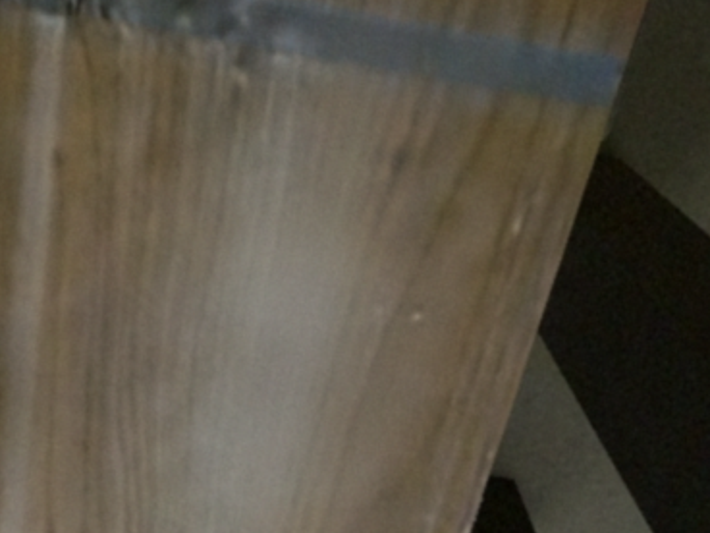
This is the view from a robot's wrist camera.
range to pixel <400, 394>: 44.9 centimetres
d(pixel <37, 116>, pixel <109, 429>): 14.4 centimetres
measured depth of pixel <109, 429>: 44.4 centimetres
pixel <332, 394> depth estimate: 44.7 centimetres
range to pixel <37, 116>: 39.0 centimetres
